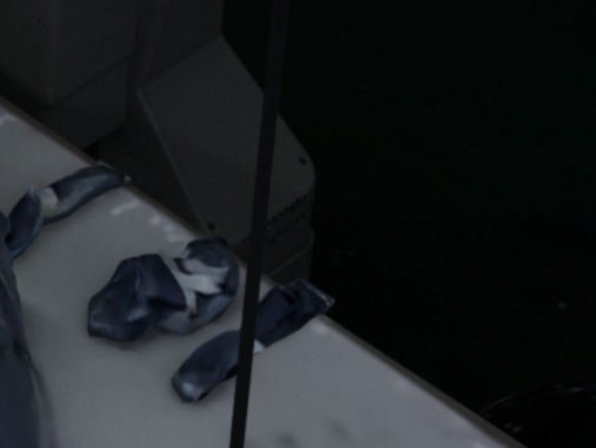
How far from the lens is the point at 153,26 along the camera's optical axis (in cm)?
445.6

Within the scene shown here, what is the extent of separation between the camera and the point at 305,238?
4628 mm

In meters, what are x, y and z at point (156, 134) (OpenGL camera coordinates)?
(-0.184, 0.116, -4.487)

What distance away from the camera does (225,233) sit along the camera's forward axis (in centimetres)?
448.0

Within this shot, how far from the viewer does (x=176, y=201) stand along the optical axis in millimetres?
4487

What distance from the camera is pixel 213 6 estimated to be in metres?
4.532

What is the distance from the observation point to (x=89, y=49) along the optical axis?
425.2cm

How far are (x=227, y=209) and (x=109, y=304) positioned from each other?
0.698 metres

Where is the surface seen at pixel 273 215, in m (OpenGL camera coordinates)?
(-0.032, 0.011, -4.527)

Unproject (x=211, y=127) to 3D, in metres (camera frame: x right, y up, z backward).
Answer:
(-0.113, 0.126, -4.527)

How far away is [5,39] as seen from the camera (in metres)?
4.245

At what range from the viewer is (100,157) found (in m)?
4.549

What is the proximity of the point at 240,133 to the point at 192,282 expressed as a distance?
72.3 centimetres

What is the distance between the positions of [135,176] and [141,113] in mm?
86

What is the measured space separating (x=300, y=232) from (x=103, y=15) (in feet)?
1.693

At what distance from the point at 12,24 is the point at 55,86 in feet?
0.304

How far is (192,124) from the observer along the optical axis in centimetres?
451.4
